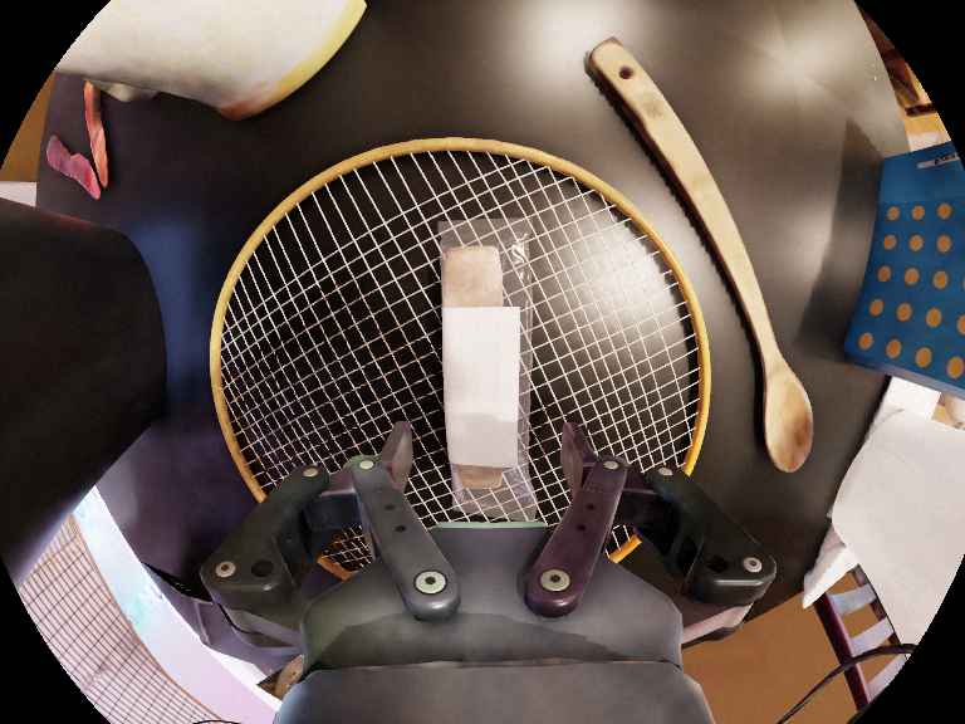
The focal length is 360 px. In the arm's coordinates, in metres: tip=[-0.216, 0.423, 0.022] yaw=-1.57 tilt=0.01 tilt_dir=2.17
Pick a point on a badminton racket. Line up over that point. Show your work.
Badminton racket: pixel (457, 145)
Spot straight below the gripper: (486, 423)
Error right in the picture ≈ -0.014 m
Error up in the picture ≈ 0.136 m
Picture right, in the arm's axes = (cos(yaw), sin(yaw)) = (cos(-1.57), sin(-1.57)) = (0.001, -1.000)
Picture up, in the arm's axes = (-sin(yaw), cos(yaw)) = (1.000, 0.001)
Move = error right × picture right + error up × picture up = -0.014 × (0.001, -1.000) + 0.136 × (1.000, 0.001) = (0.136, 0.014) m
Target = tip + move = (-0.216, 0.423) + (0.136, 0.014) = (-0.080, 0.437) m
Distance to move = √(0.136² + 0.014²) = 0.137 m
Lined up to begin with (within 0.02 m)? 0.137 ≥ 0.02, so no
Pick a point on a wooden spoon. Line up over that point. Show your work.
Wooden spoon: pixel (697, 192)
Spot straight below the gripper: (486, 423)
Error right in the picture ≈ 0.108 m
Error up in the picture ≈ 0.123 m
Picture right, in the arm's axes = (cos(yaw), sin(yaw)) = (cos(-1.57), sin(-1.57)) = (0.001, -1.000)
Picture up, in the arm's axes = (-sin(yaw), cos(yaw)) = (1.000, 0.001)
Move = error right × picture right + error up × picture up = 0.108 × (0.001, -1.000) + 0.123 × (1.000, 0.001) = (0.123, -0.108) m
Target = tip + move = (-0.216, 0.423) + (0.123, -0.108) = (-0.093, 0.315) m
Distance to move = √(0.123² + (-0.108)²) = 0.164 m
Lined up to begin with (within 0.02 m)? 0.164 ≥ 0.02, so no
